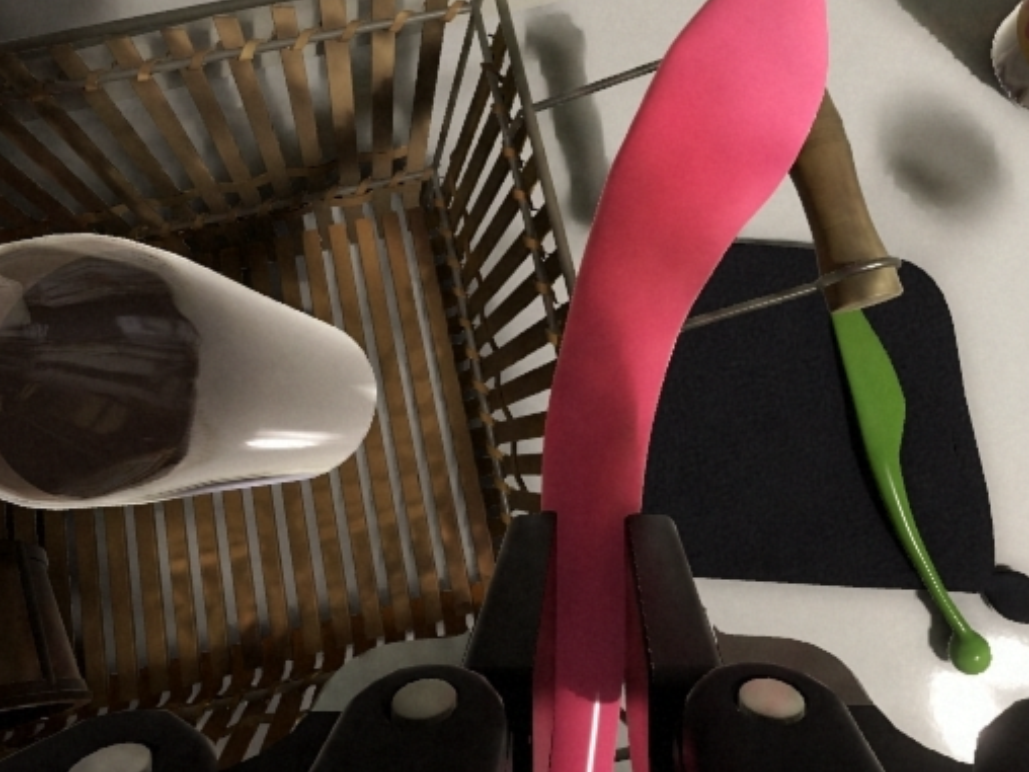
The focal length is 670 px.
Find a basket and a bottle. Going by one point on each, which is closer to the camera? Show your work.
Basket: at (456, 598), depth ≈ 26.4 cm
Bottle: at (73, 325), depth ≈ 13.1 cm
Depths: 13.1 < 26.4
Closer to the camera: bottle
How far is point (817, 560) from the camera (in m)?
0.263
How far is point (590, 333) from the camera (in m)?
0.096
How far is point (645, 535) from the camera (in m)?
0.082
